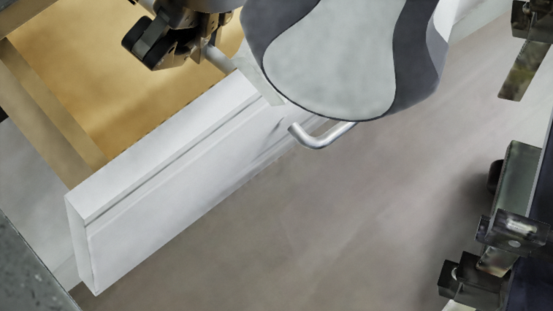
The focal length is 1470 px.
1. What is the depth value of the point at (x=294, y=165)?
176 centimeters.
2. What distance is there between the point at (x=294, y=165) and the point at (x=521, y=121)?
29 centimeters.
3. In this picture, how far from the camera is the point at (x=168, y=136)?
88 centimeters.
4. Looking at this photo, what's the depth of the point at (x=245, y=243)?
172 centimeters.
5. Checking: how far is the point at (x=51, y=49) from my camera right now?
104 centimeters.
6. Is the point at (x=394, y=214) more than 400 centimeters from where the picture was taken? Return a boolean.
False
